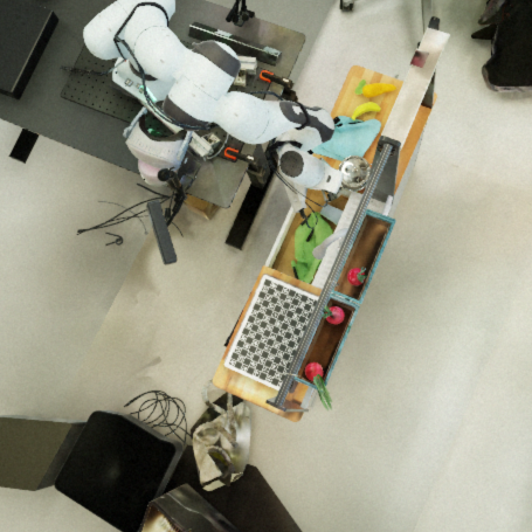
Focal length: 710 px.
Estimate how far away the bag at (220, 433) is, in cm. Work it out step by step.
True span ≈ 34.0 cm
Edge pixels: (216, 488), (223, 395)
Span in pixels = √((223 - 216)² + (488 - 395)²) = 93 px
Distance from the camera = focal length · true span / span in pixels = 710 · 34.0 / 93 = 259.6 cm
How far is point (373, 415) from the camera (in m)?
2.618
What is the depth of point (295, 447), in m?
2.628
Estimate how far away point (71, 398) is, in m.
2.761
